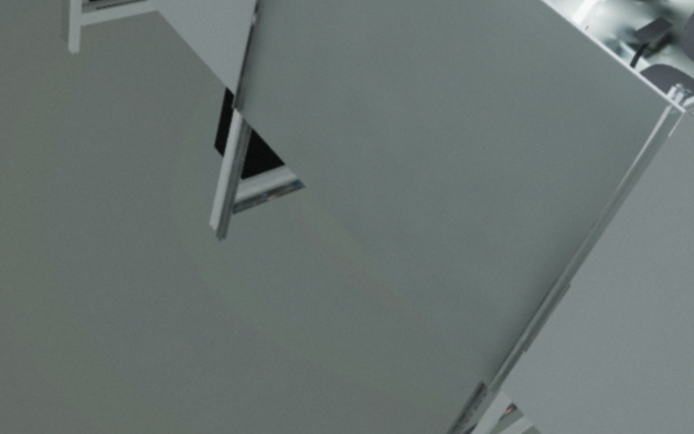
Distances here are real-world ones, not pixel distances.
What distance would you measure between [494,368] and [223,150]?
177.3 cm

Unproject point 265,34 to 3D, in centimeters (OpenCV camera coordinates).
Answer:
(-25.5, -56.9, 280.0)

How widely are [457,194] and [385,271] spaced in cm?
44.9

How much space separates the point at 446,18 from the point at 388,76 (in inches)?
11.18

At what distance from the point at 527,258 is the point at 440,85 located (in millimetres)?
490

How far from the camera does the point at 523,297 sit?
2.298 m

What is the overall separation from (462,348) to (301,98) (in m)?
0.899

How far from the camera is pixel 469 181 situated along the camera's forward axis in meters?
2.314

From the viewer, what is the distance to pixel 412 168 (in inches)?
97.22

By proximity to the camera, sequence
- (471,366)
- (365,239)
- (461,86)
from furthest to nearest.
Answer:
(365,239) > (471,366) > (461,86)

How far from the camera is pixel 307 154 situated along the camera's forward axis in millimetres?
2833

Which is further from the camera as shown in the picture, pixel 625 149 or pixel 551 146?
pixel 551 146

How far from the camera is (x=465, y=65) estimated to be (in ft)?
7.205

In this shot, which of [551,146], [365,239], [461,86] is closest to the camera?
[551,146]

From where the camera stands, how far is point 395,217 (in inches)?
102.11

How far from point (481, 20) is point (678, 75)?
8.402 ft

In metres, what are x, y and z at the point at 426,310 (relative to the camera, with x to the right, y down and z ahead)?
(0.233, 0.275, 2.623)

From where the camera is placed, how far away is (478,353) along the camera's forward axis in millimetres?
2506

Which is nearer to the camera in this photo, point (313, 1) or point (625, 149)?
point (625, 149)

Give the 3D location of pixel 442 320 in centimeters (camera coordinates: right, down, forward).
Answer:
(27.6, 29.9, 257.9)

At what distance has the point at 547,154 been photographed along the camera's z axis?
2.086 m

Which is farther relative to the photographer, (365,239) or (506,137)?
(365,239)

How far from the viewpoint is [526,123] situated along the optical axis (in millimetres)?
2104
